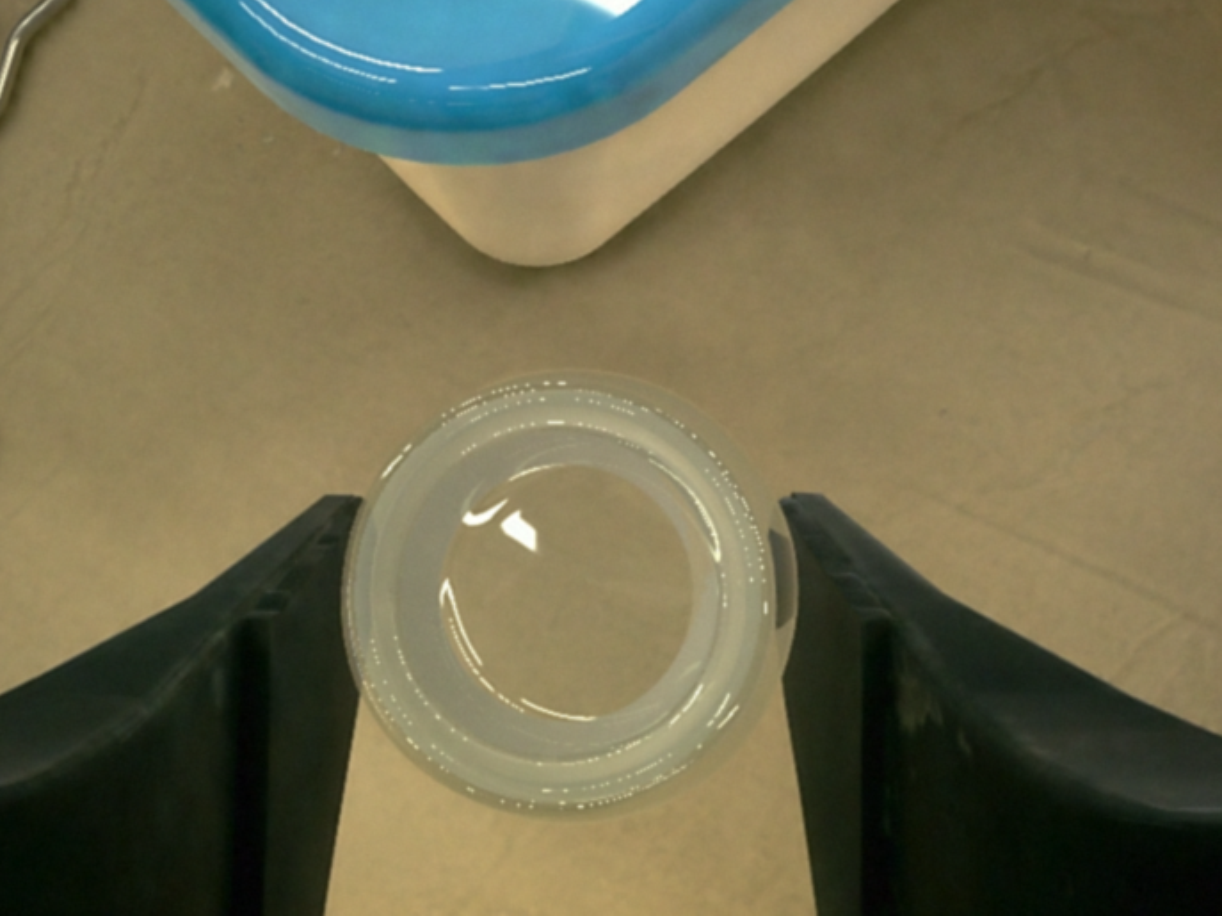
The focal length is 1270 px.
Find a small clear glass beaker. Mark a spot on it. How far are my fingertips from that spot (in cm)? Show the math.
Where the fingertips would meet: at (574, 474), depth ≈ 14.2 cm
Small clear glass beaker: at (525, 596), depth ≈ 16.9 cm
Ahead = object depth − fingertip depth = 16.9 − 14.2 = 2.7 cm
Right of the fingertips ≈ -0.6 cm
Down from the fingertips ≈ 1.8 cm
Distance = √(ahead² + right² + down²) = √(2.7² + (-0.6)² + 1.8²) = 3.3 cm
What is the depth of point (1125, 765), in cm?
6.9
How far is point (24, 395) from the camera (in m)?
0.353
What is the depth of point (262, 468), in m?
0.347
